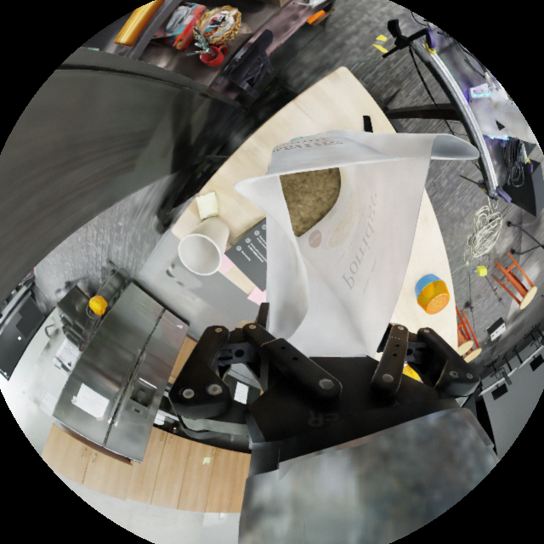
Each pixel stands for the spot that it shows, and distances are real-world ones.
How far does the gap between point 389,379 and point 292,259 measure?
8.4cm

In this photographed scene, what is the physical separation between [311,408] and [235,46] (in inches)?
32.39

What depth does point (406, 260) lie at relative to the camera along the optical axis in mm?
80

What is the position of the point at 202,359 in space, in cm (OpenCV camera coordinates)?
(-3.0, 3.8, 8.1)

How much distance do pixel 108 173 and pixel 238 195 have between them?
0.348 meters

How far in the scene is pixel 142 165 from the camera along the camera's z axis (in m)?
0.483

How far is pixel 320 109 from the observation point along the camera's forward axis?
0.313 metres

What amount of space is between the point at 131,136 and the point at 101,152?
0.096 meters

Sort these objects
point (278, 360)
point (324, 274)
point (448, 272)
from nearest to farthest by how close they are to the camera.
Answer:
point (278, 360), point (324, 274), point (448, 272)

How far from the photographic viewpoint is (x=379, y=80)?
77.6 cm

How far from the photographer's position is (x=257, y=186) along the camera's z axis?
0.301ft

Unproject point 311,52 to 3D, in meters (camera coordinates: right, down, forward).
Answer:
(0.250, -1.389, 0.730)

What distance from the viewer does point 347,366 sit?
82mm

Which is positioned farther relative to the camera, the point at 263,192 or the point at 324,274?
the point at 324,274

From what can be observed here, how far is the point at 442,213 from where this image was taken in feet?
4.155

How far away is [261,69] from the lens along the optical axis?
21.98 inches

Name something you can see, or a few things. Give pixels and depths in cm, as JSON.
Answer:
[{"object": "yellow sticky notes", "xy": [206, 205], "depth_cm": 45.6}, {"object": "cup", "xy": [203, 251], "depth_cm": 49.0}, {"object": "orange bowl", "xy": [427, 299], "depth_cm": 48.5}]

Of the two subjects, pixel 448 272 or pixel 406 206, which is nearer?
pixel 406 206
